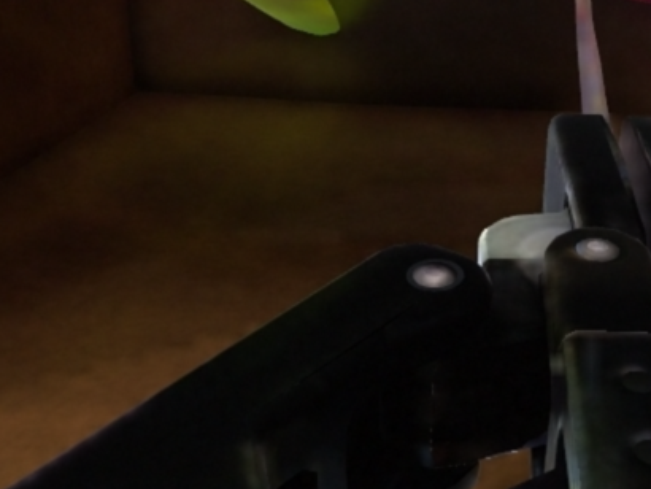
**Question:** How much farther from the camera is the surface at 19,437 than the surface at 550,451 in inches? No need to be exact. Leave out the unit.
**Answer:** 3

**Question:** From this vantage point, how far off is the surface at 232,319 in inches? No need to be exact. Leave out the unit.
**Answer:** 8

**Question:** Who is nearer to the camera, the surface at 469,191 or the surface at 77,116?
**Answer:** surface at 469,191

**Question:** Say whether the surface at 486,446 sits closer to the lens than the surface at 246,284 does. Yes or no?
**Answer:** yes

**Question:** Measure the surface at 486,446 to the surface at 232,319, straight line. Report lengths in inches. No need to be exact. Leave out the unit.
**Answer:** 4

